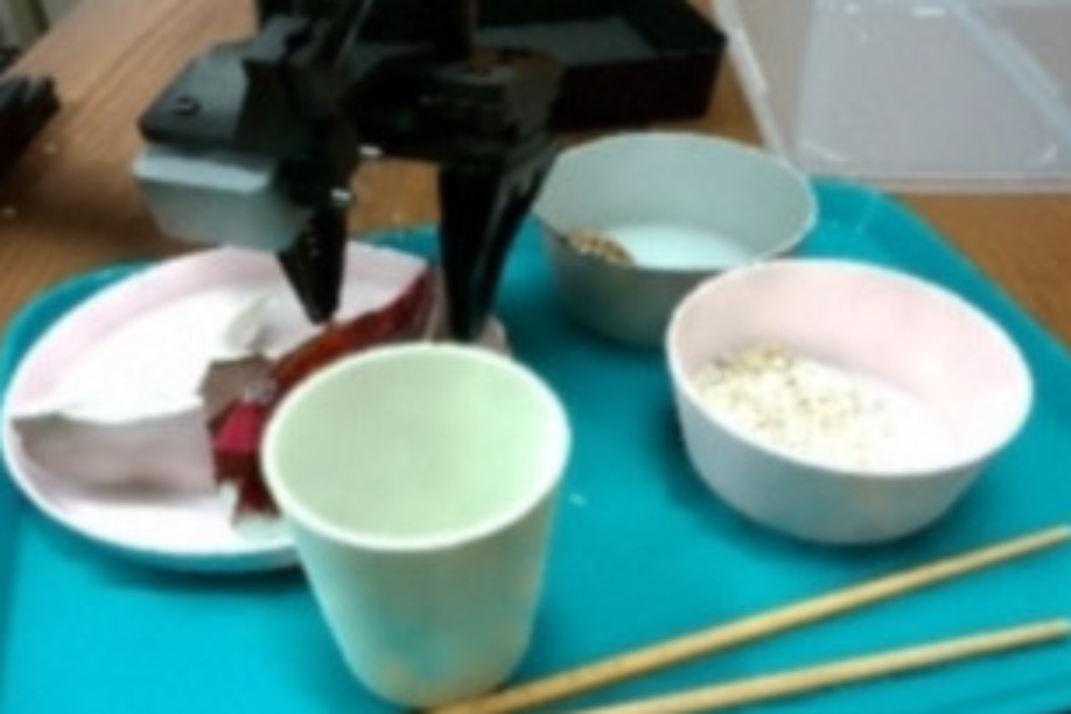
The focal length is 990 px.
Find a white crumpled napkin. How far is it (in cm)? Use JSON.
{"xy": [159, 400], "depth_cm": 32.3}
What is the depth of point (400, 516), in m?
0.309
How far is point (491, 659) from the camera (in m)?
0.271
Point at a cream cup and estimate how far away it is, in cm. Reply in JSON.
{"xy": [467, 498], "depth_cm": 30.6}
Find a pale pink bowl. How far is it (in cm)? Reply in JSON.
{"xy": [960, 351], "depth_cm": 36.0}
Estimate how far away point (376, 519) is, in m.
0.305
